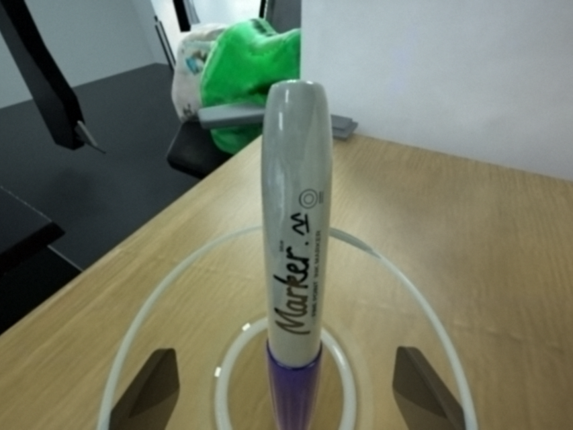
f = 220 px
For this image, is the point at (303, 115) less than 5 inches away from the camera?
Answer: Yes.
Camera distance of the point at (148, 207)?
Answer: 51.8 inches.
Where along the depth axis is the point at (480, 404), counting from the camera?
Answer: 5.0 inches.
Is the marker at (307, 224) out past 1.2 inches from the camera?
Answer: Yes.
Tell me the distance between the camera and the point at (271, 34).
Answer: 24.4 inches.
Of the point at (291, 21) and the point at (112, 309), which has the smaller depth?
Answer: The point at (112, 309).
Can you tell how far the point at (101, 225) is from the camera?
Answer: 48.4 inches.
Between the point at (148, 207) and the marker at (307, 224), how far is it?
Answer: 59.4 inches.
